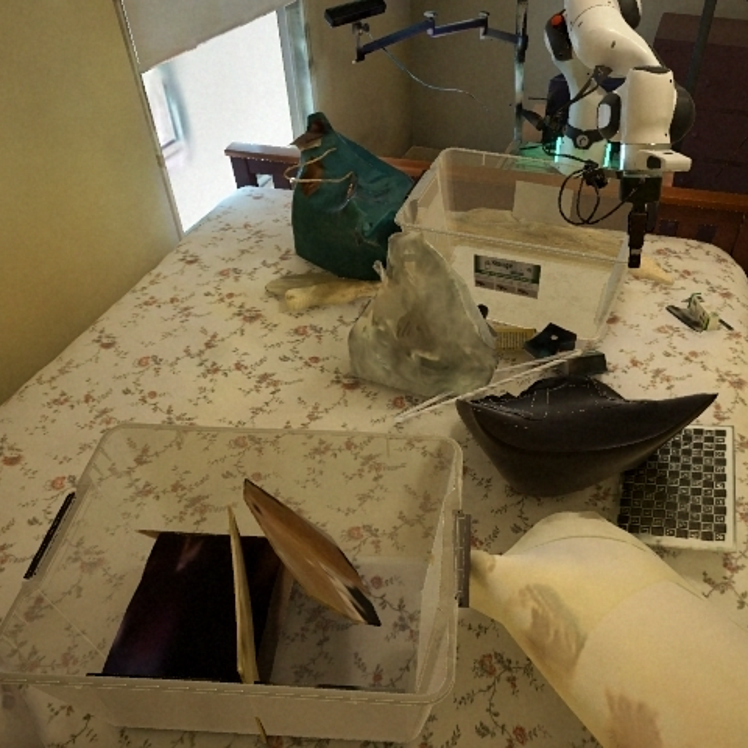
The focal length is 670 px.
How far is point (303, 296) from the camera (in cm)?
167.6
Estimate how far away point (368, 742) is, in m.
0.942
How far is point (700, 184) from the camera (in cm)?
301.3
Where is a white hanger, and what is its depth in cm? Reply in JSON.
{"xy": [577, 352], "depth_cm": 139.0}
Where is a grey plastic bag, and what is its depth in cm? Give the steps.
Pixel: (426, 329)
Edge pixels: (369, 298), (495, 340)
Size in pixels = sqrt((495 - 369)**2 + (340 - 298)**2) = 133 px
Actual size ~ 27.2 cm
Depth = focal length * actual size / size in pixels = 670 * 27.2 / 133 = 137.0 cm
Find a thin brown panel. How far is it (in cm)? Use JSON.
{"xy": [331, 563], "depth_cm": 101.8}
